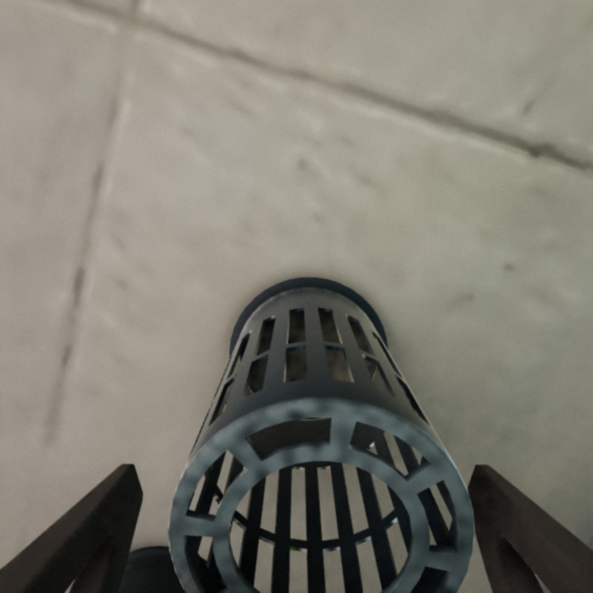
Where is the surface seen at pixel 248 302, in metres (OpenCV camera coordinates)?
(-0.024, 0.003, 0.175)

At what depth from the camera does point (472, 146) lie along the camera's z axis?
6.32 inches

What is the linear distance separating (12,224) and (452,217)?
20.9 centimetres

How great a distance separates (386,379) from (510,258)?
0.405 ft

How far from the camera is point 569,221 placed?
0.545ft

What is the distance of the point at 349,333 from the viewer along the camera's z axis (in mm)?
108

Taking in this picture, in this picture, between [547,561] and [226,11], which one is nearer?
[547,561]

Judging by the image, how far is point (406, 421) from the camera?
0.219ft

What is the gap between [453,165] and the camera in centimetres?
16.2

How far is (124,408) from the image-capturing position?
186 millimetres

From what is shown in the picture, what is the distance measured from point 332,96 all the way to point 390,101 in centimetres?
2.6

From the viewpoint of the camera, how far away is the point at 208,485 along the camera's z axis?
0.100 meters

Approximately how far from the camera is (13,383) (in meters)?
0.184

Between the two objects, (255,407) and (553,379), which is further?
(553,379)

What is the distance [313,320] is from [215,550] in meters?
0.065

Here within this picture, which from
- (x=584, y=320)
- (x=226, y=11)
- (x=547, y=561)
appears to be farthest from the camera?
(x=584, y=320)

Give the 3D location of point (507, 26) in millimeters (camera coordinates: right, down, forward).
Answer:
(90, -116, 152)
